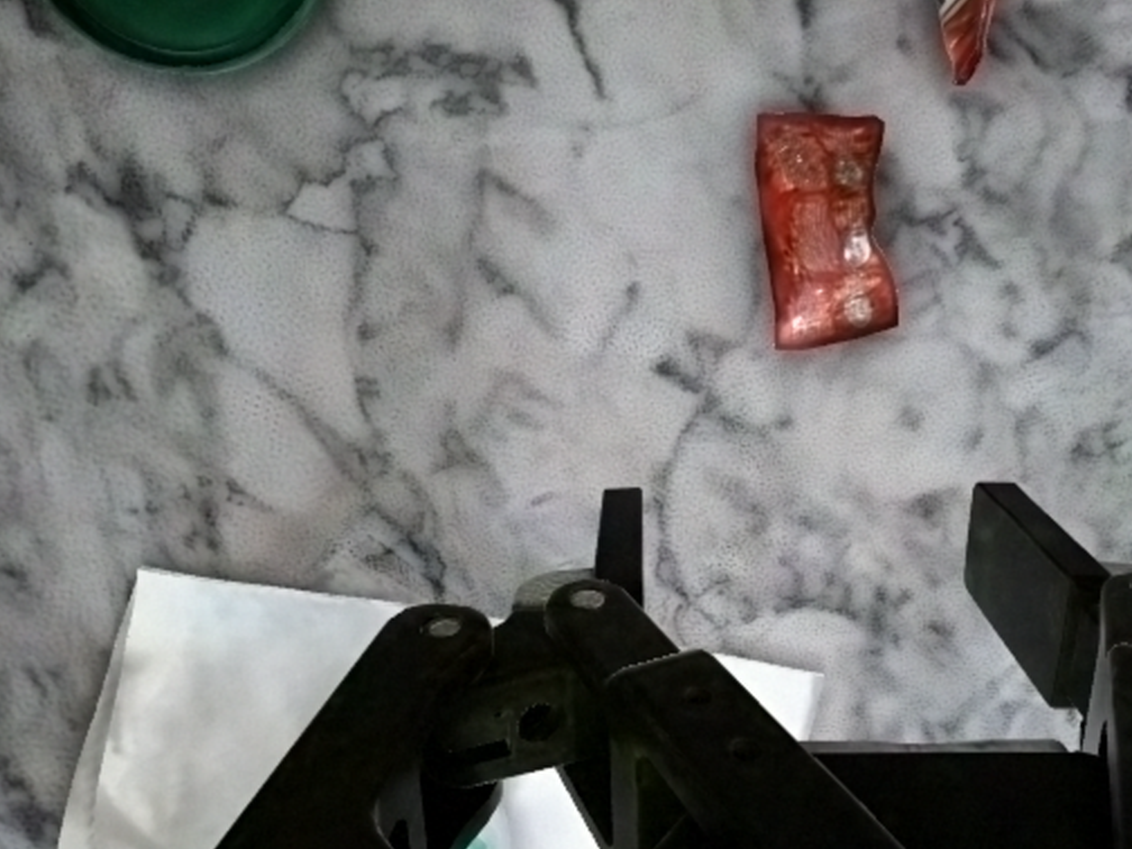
[request] Depth estimate for the red sachet at column 834, row 290, please.
[reply] roughly 25.3 cm
[request] will need to grip the red sachet at column 834, row 290, how wide is it
[reply] roughly 3.1 cm
